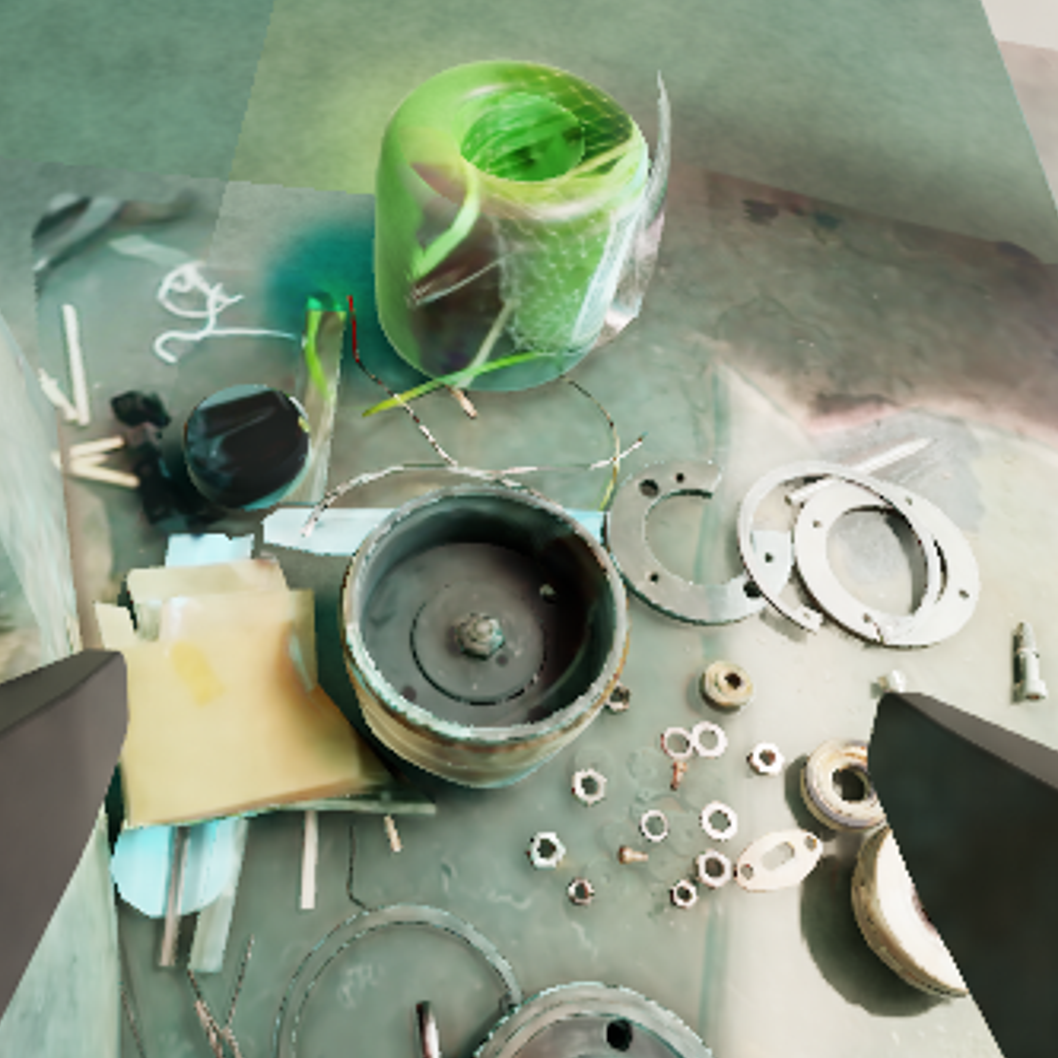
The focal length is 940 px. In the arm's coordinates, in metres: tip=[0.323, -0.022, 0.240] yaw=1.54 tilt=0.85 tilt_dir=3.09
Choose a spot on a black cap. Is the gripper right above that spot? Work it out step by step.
Black cap: pixel (268, 452)
Where the gripper would land: (415, 942)
Gap right in the picture: about -0.073 m
Gap up in the picture: about 0.182 m
Picture right, in the arm's axes = (cos(yaw), sin(yaw)) = (cos(1.54), sin(1.54)) = (0.031, 1.000)
Picture up, in the arm's axes = (-sin(yaw), cos(yaw)) = (-1.000, 0.031)
Move = gap right * picture right + gap up * picture up = -0.073 * (0.031, 1.000) + 0.182 * (-1.000, 0.031) = (-0.184, -0.067) m
New position = tip + move = (0.323, -0.022) + (-0.184, -0.067) = (0.139, -0.089) m
Distance to move = sqrt((-0.184)^2 + (-0.067)^2) = 0.196 m
Lined up (within 0.02 m)? 0.196 >= 0.02, so no
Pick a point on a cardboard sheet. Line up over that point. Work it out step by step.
Cardboard sheet: pixel (227, 754)
Where the gripper would land: (415, 942)
Gap right in the picture: about -0.069 m
Gap up in the picture: about 0.052 m
Picture right, in the arm's axes = (cos(yaw), sin(yaw)) = (cos(1.54), sin(1.54)) = (0.031, 1.000)
Picture up, in the arm's axes = (-sin(yaw), cos(yaw)) = (-1.000, 0.031)
Move = gap right * picture right + gap up * picture up = -0.069 * (0.031, 1.000) + 0.052 * (-1.000, 0.031) = (-0.054, -0.067) m
New position = tip + move = (0.323, -0.022) + (-0.054, -0.067) = (0.269, -0.089) m
Distance to move = sqrt((-0.054)^2 + (-0.067)^2) = 0.086 m
Lined up before moving (within 0.02 m)? 0.086 >= 0.02, so no
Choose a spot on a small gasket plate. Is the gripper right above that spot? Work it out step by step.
Small gasket plate: pixel (789, 872)
Where the gripper would land: (415, 942)
Gap right in the picture: about 0.135 m
Gap up in the picture: about 0.029 m
Picture right, in the arm's axes = (cos(yaw), sin(yaw)) = (cos(1.54), sin(1.54)) = (0.031, 1.000)
Picture up, in the arm's axes = (-sin(yaw), cos(yaw)) = (-1.000, 0.031)
Move = gap right * picture right + gap up * picture up = 0.135 * (0.031, 1.000) + 0.029 * (-1.000, 0.031) = (-0.025, 0.136) m
New position = tip + move = (0.323, -0.022) + (-0.025, 0.136) = (0.298, 0.114) m
Distance to move = sqrt((-0.025)^2 + 0.136^2) = 0.138 m
Lined up (within 0.02 m)? 0.138 >= 0.02, so no
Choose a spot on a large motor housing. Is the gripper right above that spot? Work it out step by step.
Large motor housing: pixel (433, 624)
Where the gripper would land: (415, 942)
Gap right in the picture: about -0.001 m
Gap up in the picture: about 0.100 m
Picture right, in the arm's axes = (cos(yaw), sin(yaw)) = (cos(1.54), sin(1.54)) = (0.031, 1.000)
Picture up, in the arm's axes = (-sin(yaw), cos(yaw)) = (-1.000, 0.031)
Move = gap right * picture right + gap up * picture up = -0.001 * (0.031, 1.000) + 0.100 * (-1.000, 0.031) = (-0.100, 0.002) m
New position = tip + move = (0.323, -0.022) + (-0.100, 0.002) = (0.223, -0.020) m
Distance to move = sqrt((-0.100)^2 + 0.002^2) = 0.100 m
Lined up (within 0.02 m)? 0.100 >= 0.02, so no
